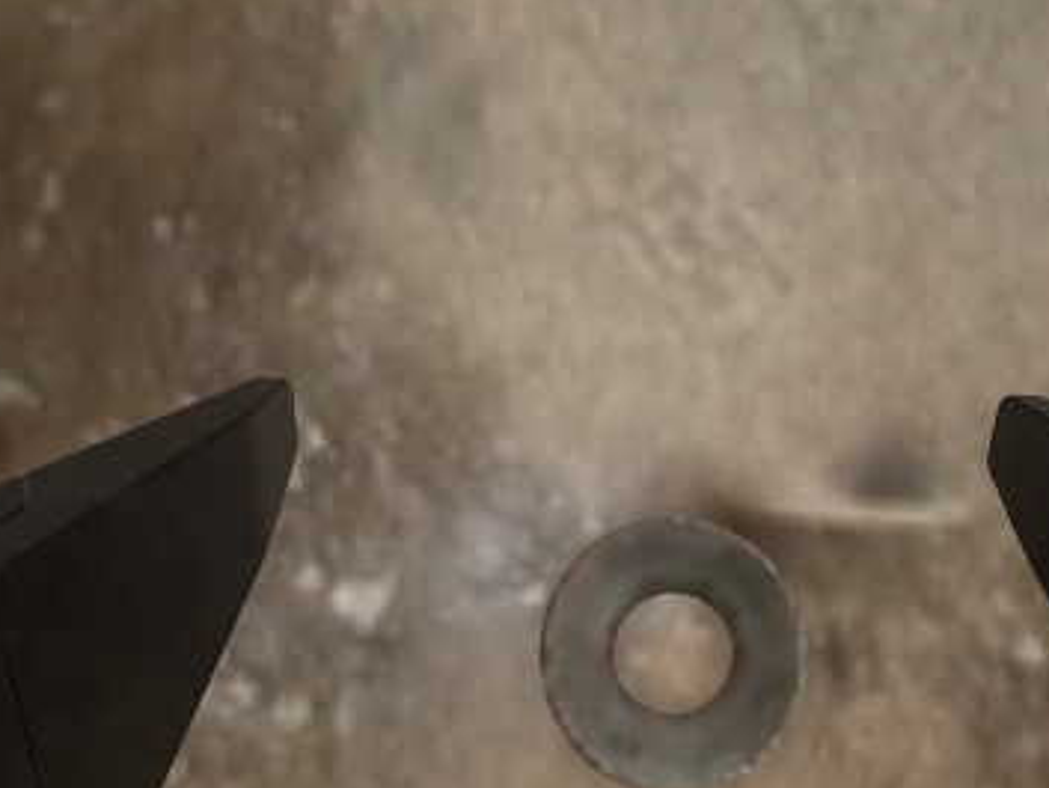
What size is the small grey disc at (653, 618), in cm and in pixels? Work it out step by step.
True span: about 5.6 cm
Opposite edges: (610, 532), (733, 778)
Span in the image = sqrt((733 - 610)^2 + (778 - 532)^2) = 275 px
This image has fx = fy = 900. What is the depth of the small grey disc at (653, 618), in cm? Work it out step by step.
Distance = focal length * true span / span in the image = 900 * 5.6 / 275 = 18.3 cm
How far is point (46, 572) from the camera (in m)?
0.064
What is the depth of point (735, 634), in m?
0.189
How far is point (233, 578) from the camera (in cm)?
9.3
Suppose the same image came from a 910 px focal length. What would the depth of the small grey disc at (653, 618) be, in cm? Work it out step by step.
Distance = focal length * true span / span in the image = 910 * 5.6 / 275 = 18.5 cm
